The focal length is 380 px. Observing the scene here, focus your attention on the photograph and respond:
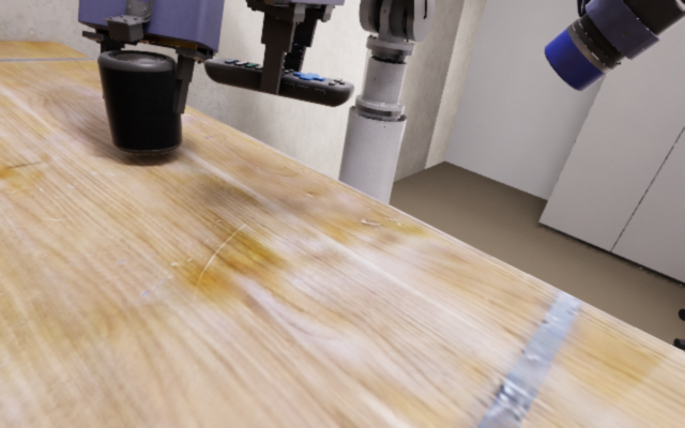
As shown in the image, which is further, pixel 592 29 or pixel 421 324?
pixel 592 29

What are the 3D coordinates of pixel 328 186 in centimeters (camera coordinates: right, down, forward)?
(-1.8, -3.4, 47.2)

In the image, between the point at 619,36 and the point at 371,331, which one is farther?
the point at 619,36

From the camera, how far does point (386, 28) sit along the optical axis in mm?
913

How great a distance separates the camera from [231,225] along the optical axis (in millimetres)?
369

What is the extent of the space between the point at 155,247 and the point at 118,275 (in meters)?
0.041

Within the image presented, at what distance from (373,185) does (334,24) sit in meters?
0.978

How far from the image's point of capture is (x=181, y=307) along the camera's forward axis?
27.0cm

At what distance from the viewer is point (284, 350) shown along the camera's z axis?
25.1 cm

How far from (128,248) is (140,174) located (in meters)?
0.144

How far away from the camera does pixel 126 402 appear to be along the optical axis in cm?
20.7

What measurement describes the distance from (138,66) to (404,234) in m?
0.327

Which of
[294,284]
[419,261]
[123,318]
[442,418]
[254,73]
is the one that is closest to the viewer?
[442,418]

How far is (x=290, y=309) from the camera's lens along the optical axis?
11.15 inches

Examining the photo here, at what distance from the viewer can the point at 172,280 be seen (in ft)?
0.959

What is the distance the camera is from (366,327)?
278 millimetres

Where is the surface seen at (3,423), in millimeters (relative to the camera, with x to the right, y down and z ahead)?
(-168, 104, 190)

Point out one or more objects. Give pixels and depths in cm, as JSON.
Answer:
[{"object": "black tv remote", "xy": [295, 87], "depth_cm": 33.3}, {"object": "black speaker", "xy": [127, 103], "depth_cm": 41.2}]
